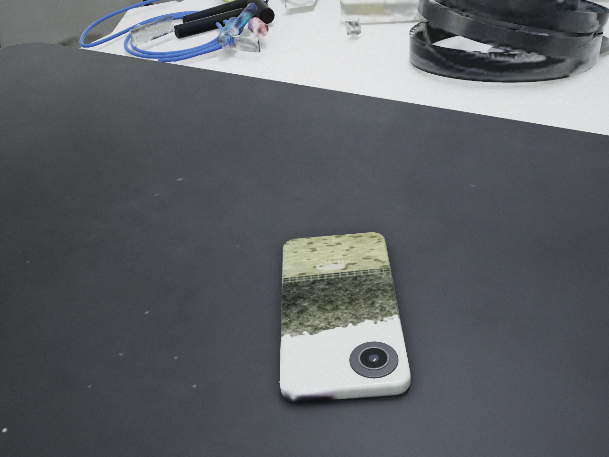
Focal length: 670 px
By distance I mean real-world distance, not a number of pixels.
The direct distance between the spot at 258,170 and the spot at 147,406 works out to 0.27 m.
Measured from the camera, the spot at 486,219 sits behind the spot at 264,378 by 0.11 m.
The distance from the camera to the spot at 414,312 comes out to 0.44 m.
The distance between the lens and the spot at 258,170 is 0.61 m.
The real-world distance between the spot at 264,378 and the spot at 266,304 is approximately 0.07 m.
